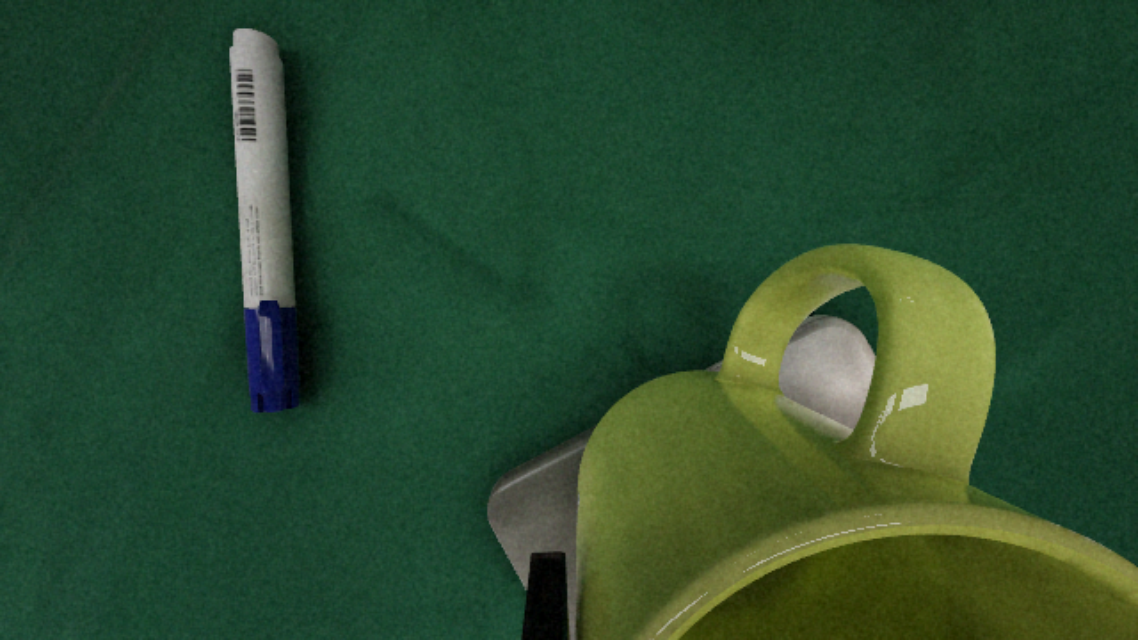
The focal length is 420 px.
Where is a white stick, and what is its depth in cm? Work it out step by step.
Location: (265, 96)
Endpoints: (254, 30), (270, 300)
Size in pixels = √((270 − 254)² + (300 − 30)²) = 270 px
True size ≈ 9.1 cm
Depth = focal length × true size / size in pixels = 420 × 9.1 / 270 = 14.2 cm
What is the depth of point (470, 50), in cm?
14.7
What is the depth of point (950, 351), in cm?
6.1
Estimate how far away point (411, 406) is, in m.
0.159
